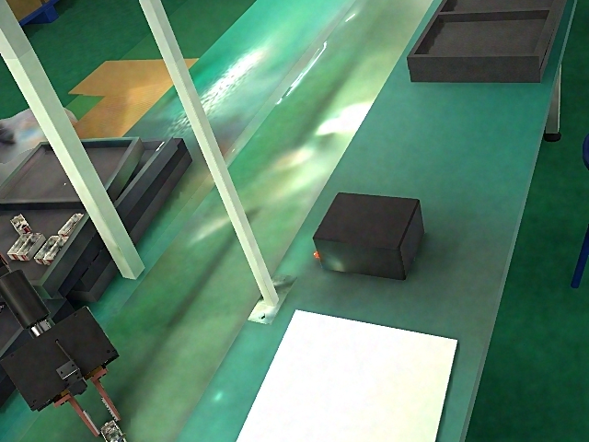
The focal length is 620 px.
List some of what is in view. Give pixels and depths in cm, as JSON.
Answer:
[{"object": "pale bar", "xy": [48, 106], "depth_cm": 95.2}, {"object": "housing", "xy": [22, 238], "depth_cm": 114.3}, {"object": "tray", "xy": [133, 215], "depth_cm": 123.5}, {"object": "black box", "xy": [392, 226], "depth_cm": 98.2}]

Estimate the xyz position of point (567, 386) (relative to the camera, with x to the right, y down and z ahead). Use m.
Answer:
(0.659, 0.399, 1.490)

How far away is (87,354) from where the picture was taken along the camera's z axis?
2.999 feet

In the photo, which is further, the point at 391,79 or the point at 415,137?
the point at 391,79

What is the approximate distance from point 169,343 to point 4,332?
305 millimetres

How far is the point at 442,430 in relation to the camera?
0.788m

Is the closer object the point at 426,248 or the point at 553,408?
the point at 426,248

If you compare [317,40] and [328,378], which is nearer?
[328,378]

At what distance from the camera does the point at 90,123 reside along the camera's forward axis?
2.582 meters

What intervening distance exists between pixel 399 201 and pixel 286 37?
3.177 feet

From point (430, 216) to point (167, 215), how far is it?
21.48 inches

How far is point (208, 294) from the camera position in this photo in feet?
3.592

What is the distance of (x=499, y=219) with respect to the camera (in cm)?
104.3

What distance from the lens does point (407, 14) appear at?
5.736 feet

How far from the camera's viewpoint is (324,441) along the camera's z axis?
2.665 ft

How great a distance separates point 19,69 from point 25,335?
0.440 m

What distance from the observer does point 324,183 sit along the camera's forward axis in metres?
1.252

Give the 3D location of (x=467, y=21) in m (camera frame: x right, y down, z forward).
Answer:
(0.423, -0.489, 1.514)
